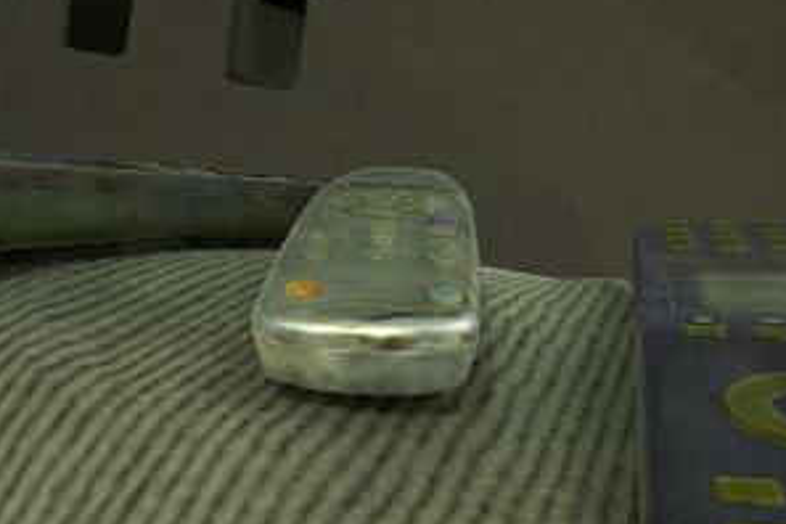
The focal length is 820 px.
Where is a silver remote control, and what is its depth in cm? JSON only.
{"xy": [408, 239], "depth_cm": 19.2}
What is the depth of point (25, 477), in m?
0.15
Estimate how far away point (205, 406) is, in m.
0.16
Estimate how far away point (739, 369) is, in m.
0.14
